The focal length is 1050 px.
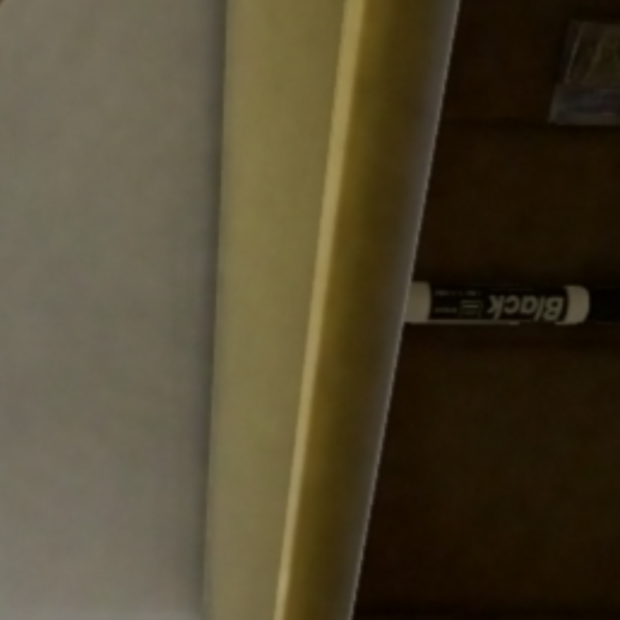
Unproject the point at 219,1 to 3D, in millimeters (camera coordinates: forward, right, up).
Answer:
(462, -39, 127)

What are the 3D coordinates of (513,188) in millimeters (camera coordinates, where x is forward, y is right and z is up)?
(503, 89, 52)

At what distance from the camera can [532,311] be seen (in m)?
0.507

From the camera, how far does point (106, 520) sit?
548 mm

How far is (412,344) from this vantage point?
1.711ft

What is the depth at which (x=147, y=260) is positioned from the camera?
498 mm

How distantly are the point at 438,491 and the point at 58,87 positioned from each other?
10.86 inches

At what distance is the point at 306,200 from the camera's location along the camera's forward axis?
261mm

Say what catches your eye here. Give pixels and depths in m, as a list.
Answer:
- small grey square [606,82]: 0.476 m
- black marker pen [546,303]: 0.507 m

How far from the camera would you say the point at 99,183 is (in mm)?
481

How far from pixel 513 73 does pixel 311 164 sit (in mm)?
247

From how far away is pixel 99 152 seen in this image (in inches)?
18.75

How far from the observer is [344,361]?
0.053 metres

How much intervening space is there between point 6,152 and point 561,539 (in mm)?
351
